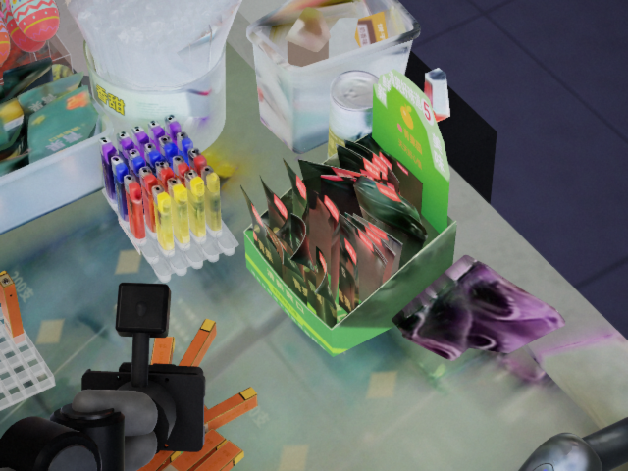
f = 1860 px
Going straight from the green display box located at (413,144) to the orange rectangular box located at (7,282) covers thirty-eight centimetres.
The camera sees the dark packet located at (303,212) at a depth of one hundred seventy-one centimetres.
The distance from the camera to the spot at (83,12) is one hundred seventy-five centimetres.
